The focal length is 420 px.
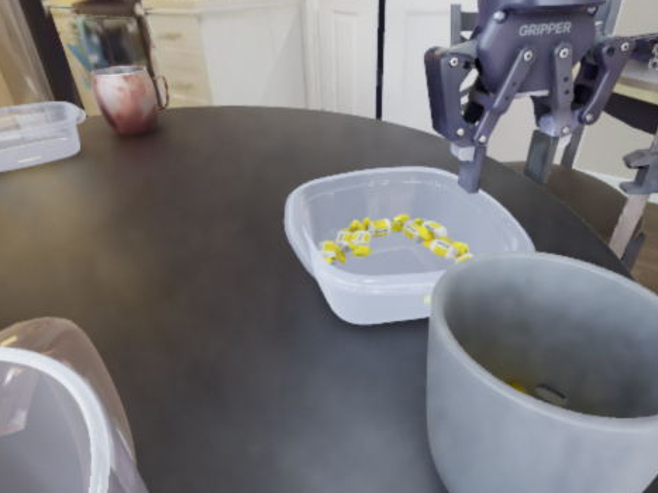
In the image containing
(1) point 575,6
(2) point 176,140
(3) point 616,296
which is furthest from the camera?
(2) point 176,140

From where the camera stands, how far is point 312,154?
1.955 ft

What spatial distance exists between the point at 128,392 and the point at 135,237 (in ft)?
0.66

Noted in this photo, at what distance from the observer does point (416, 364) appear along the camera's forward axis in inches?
10.72

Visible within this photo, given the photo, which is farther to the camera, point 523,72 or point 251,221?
point 251,221

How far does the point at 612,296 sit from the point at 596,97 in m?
0.19

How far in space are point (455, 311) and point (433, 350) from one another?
1.52 inches

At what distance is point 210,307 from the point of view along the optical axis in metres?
0.33

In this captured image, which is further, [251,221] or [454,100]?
[251,221]

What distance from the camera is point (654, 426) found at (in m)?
0.12

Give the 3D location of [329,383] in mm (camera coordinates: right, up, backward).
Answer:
(0, -85, -262)

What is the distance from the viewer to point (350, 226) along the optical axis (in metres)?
0.39

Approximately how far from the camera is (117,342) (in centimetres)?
29.8

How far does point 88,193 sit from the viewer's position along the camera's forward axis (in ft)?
1.69

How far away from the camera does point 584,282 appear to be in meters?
0.18

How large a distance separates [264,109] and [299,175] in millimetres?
342

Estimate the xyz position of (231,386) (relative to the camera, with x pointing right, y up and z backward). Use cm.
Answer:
(-6.1, -8.8, -26.2)
